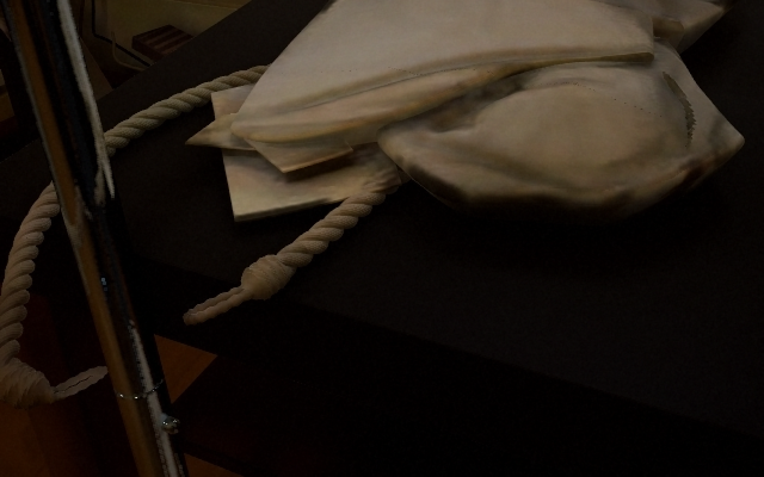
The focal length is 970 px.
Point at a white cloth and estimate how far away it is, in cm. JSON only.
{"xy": [599, 104], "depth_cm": 43.9}
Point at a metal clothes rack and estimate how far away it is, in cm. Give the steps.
Location: (103, 246)
Opposite edges: (71, 245), (127, 228)
Size in the image = sqrt((127 - 71)**2 + (245 - 228)**2) = 59 px
Physical size ~ 2.5 cm
Distance from the camera = focal length * physical size / size in the image = 970 * 2.5 / 59 = 41.1 cm
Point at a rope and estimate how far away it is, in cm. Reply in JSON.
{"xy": [14, 372], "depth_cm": 36.8}
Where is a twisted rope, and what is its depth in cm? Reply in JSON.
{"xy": [319, 237], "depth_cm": 43.1}
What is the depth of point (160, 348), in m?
1.08
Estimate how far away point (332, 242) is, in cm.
44.4
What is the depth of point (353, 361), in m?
0.41
